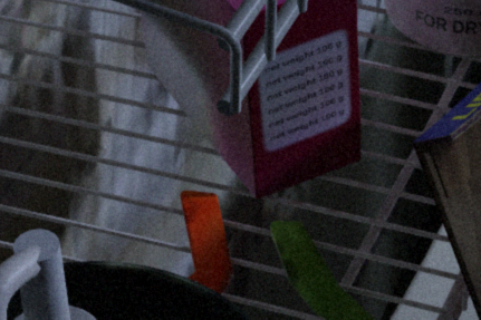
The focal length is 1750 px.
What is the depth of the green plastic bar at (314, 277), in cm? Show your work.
Actual size: about 2.1 cm
Edge pixels: (297, 290), (328, 267)
Apparent size = sqrt((328 - 297)^2 + (290 - 267)^2) = 39 px
Depth = focal length * actual size / apparent size = 1750 * 2.1 / 39 = 94.2 cm
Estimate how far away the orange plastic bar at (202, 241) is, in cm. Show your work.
Actual size: about 2.0 cm
Edge pixels: (189, 243), (226, 240)
Apparent size = sqrt((226 - 189)^2 + (243 - 240)^2) = 37 px
Depth = focal length * actual size / apparent size = 1750 * 2.0 / 37 = 94.6 cm
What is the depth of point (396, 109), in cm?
224.1
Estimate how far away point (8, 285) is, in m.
0.509
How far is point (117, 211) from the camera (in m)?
1.406
